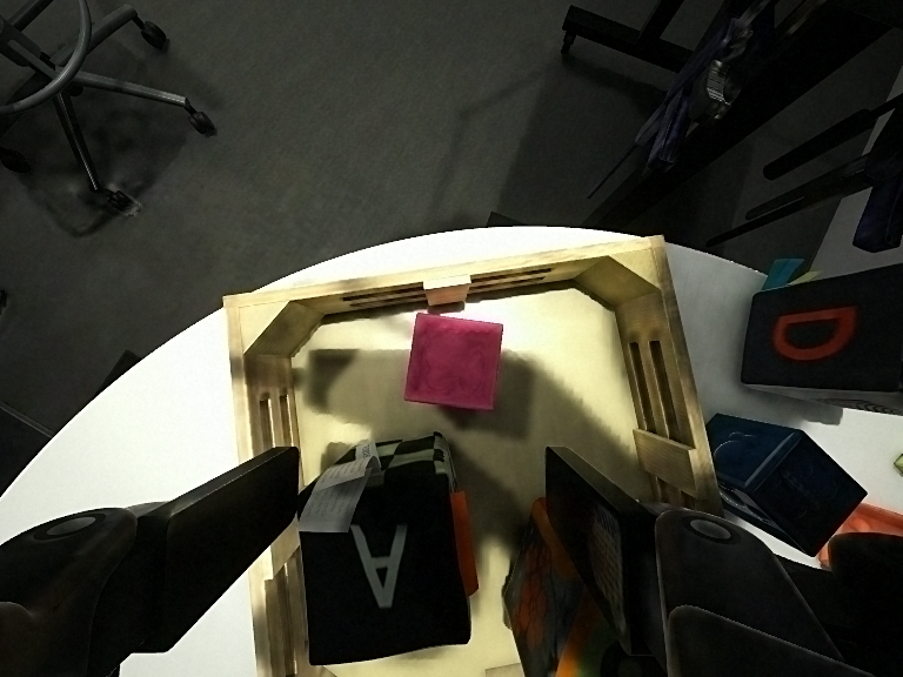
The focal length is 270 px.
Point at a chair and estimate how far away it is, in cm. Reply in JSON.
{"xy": [64, 73], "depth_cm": 71.9}
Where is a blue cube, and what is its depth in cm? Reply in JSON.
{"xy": [776, 491], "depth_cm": 16.3}
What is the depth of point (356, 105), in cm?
102.6
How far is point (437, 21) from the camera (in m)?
1.065
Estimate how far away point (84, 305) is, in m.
0.936
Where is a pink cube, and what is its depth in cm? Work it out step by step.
Location: (448, 375)
Opposite edges: (410, 356), (498, 368)
Size in pixels = sqrt((498 - 410)^2 + (368 - 356)^2) = 89 px
Physical size ≈ 5.3 cm
Depth = focal length * physical size / size in pixels = 270 * 5.3 / 89 = 16.1 cm
